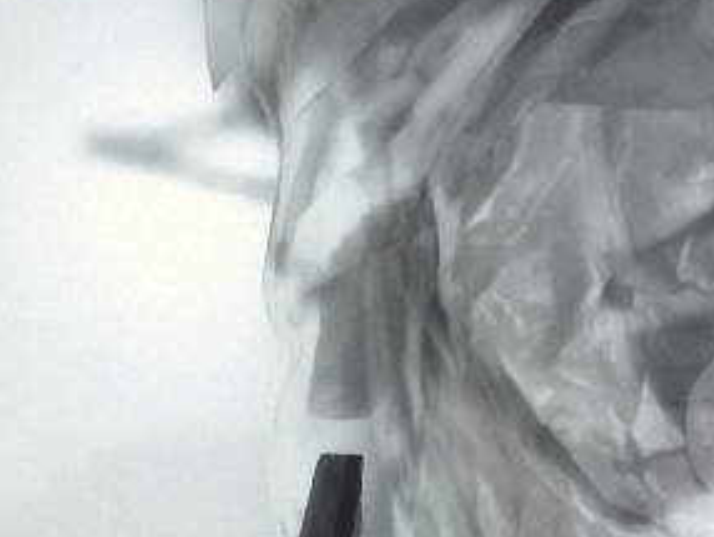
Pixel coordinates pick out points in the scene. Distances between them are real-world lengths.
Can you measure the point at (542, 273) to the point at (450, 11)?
6.9 centimeters
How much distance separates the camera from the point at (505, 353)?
24.2 centimeters
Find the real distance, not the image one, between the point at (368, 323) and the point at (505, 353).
5.5 centimeters
